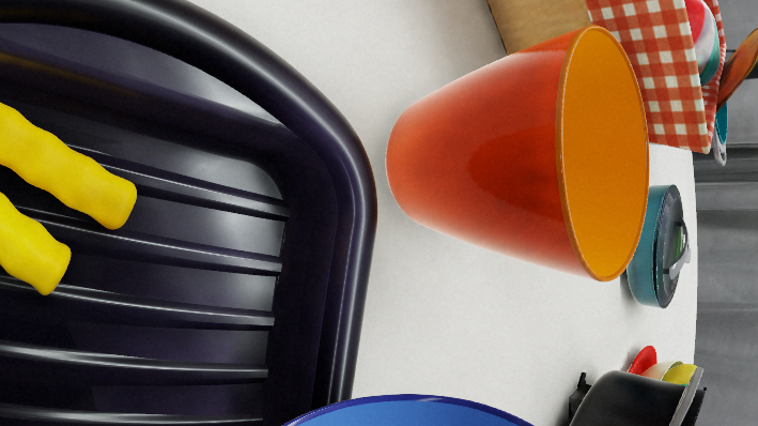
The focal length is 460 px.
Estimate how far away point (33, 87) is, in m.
0.085
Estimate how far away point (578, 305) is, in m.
0.291
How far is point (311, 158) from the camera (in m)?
0.124
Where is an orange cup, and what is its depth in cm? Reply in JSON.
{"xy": [519, 163], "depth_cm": 11.3}
